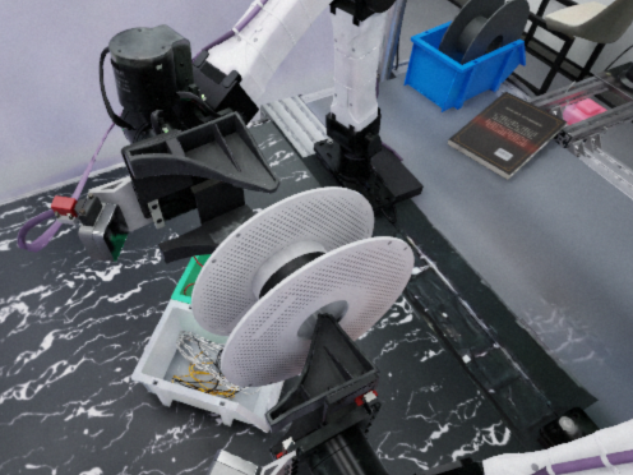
Seen from the camera, the blue bin seen at (x=456, y=87) lies further off than the white round plastic spool seen at (x=317, y=247) by about 23.7 inches.
From the lens, the book seen at (x=483, y=141) is about 38.5 inches away.
From the blue bin seen at (x=456, y=87) to the book seen at (x=483, y=141) it is 5.5 inches.
Of point (x=486, y=278) and point (x=433, y=171), the more distant from the viewpoint is point (x=433, y=171).
